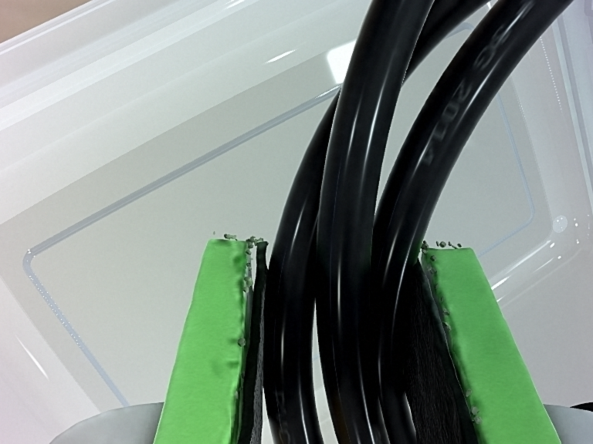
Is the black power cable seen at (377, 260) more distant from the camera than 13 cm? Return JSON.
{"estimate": false}
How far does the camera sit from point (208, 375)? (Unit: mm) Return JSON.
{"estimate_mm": 53}
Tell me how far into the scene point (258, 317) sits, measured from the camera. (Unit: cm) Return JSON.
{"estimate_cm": 6.0}
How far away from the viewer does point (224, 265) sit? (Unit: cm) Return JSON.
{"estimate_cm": 6.9}
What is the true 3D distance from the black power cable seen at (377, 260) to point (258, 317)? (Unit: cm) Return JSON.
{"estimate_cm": 1.8}
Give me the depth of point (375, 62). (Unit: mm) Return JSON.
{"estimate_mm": 61}
